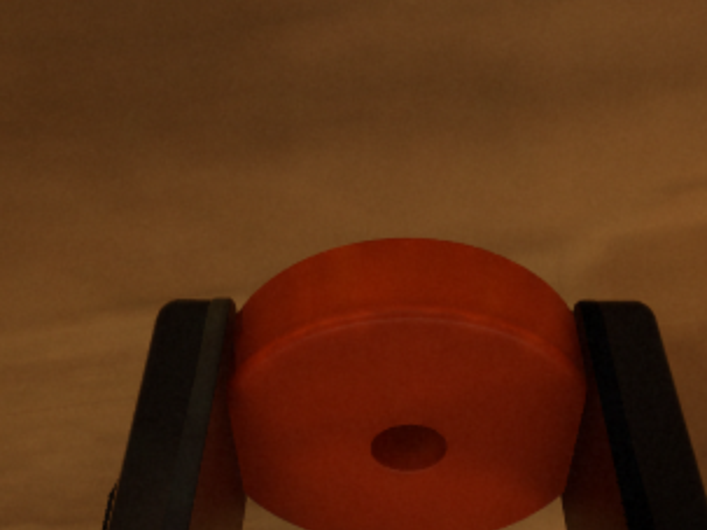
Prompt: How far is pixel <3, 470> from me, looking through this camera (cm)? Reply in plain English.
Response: From the lens, pixel <3, 470> is about 21.1 centimeters away.

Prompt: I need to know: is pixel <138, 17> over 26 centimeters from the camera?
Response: No

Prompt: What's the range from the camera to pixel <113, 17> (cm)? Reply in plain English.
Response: From where the picture was taken, pixel <113, 17> is about 14.0 centimeters away.

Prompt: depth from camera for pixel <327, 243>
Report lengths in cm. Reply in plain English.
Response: Pixel <327, 243> appears at a camera distance of 16.6 centimeters.

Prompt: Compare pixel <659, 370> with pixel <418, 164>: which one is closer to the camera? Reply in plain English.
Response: The nearer to the camera, of pixel <659, 370> and pixel <418, 164>, is pixel <659, 370>.

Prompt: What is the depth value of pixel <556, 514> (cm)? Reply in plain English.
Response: The distance from the camera to pixel <556, 514> is 21.6 centimeters.

